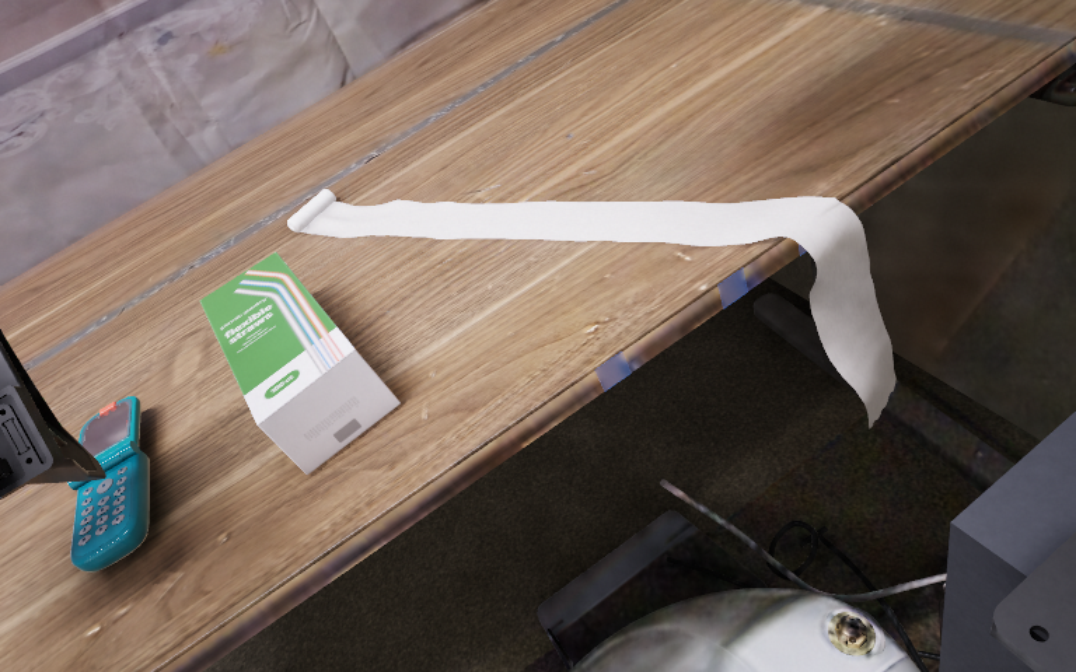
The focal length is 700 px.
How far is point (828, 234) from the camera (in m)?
0.464
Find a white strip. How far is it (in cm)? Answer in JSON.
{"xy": [835, 234], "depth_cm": 46.8}
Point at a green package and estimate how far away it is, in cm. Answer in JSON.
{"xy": [261, 317], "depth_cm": 51.5}
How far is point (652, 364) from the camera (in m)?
1.593
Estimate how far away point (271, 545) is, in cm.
43.4
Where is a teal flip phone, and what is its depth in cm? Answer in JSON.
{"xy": [122, 492], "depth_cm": 48.9}
